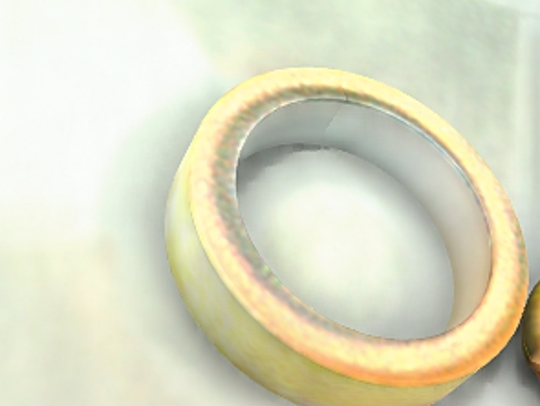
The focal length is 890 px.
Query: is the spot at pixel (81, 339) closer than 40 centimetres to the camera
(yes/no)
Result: Yes
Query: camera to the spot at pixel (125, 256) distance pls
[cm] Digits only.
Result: 22.2
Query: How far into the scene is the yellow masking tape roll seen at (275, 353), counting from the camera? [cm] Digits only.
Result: 20.3
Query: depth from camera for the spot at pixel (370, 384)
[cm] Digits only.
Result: 20.2
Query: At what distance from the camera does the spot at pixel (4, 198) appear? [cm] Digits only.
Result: 21.9
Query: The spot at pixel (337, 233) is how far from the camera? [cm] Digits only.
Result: 25.1
